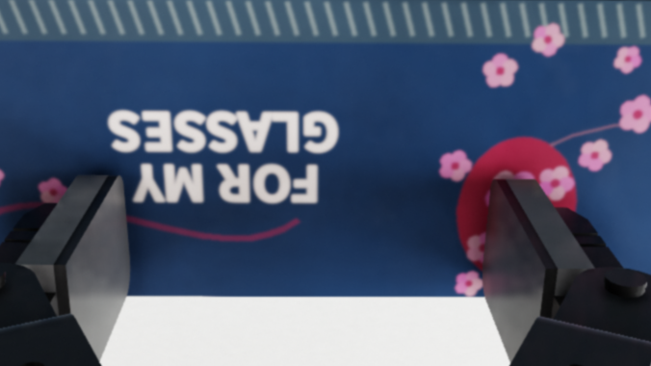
Question: Of pixel (38, 308) and pixel (451, 205), which has the smaller depth?
Answer: pixel (38, 308)

Question: Distance of pixel (616, 139) from the lens in inches? Digits only.
Answer: 6.0

Question: depth from camera for pixel (464, 64)
(Unit: inches) Digits only.
Answer: 5.8

Question: Give me the depth of pixel (88, 232). (Unit: inches) Digits only.
Answer: 5.1

Question: Can you measure pixel (464, 64) to pixel (88, 232) in inches? Digits only.
Answer: 2.5

Question: distance camera pixel (477, 215)
(Unit: inches) Digits only.
Answer: 6.2

Question: Give the depth of pixel (260, 264) relative to the camera. (Unit: inches) Digits only.
Answer: 6.3

Question: Next, the distance between pixel (616, 139) and pixel (477, 215). (Unit: inches) Digits only.
Answer: 1.0

